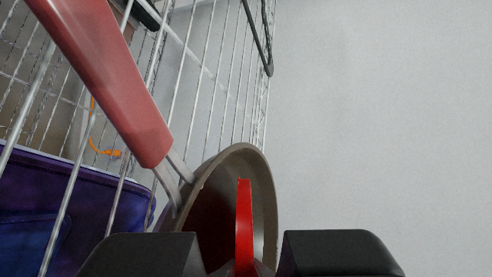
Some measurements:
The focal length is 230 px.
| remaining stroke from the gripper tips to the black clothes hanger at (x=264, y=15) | 35.9 centimetres |
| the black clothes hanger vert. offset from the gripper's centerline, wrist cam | 17.7 centimetres up |
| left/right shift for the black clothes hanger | 3.8 centimetres right |
